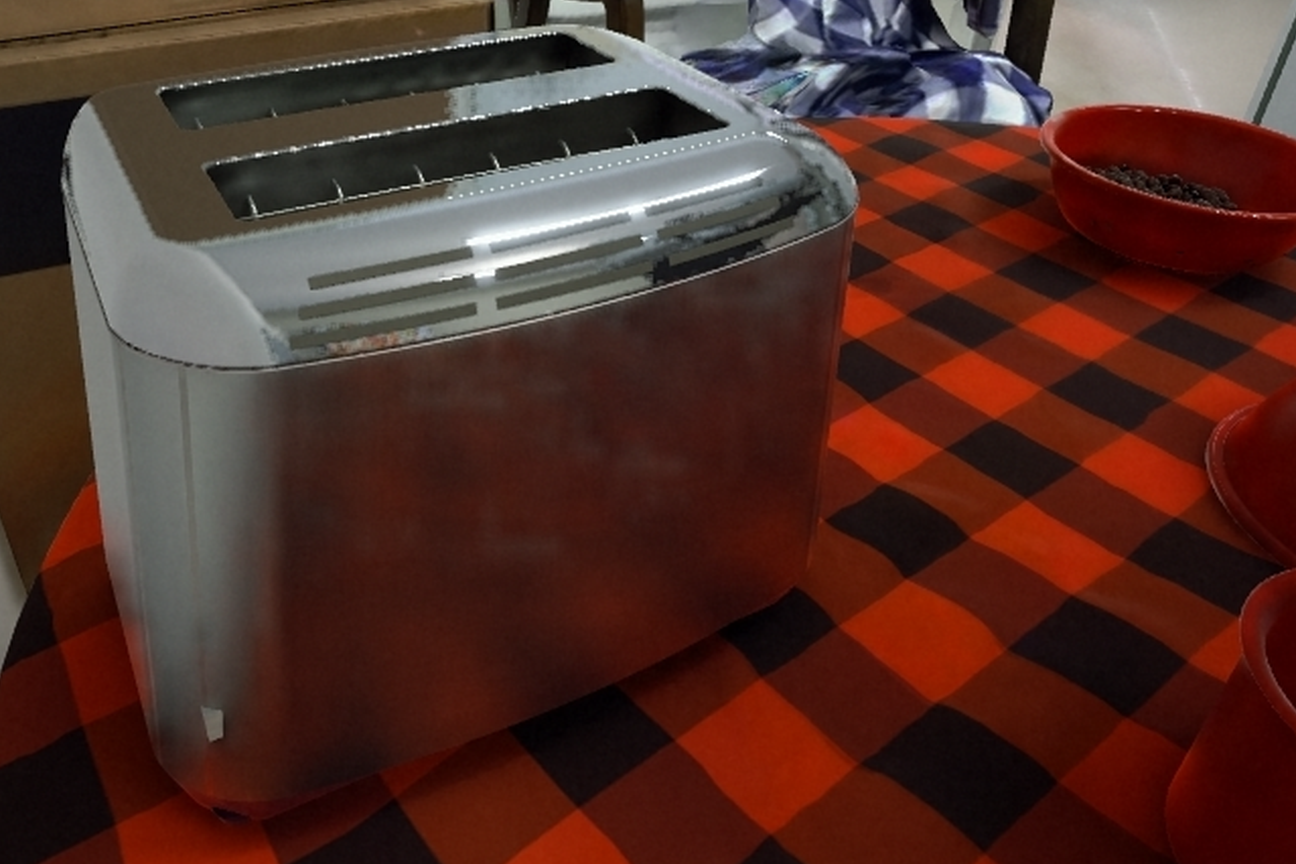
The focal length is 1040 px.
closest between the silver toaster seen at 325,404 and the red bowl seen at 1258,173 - The silver toaster
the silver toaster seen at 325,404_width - 208 millimetres
